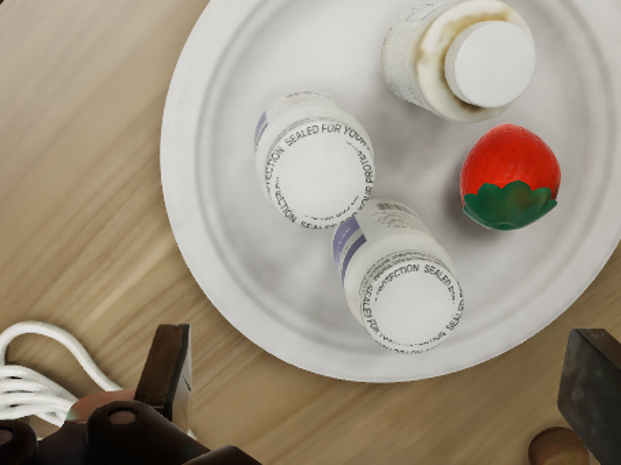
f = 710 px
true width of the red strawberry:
4.1 centimetres.
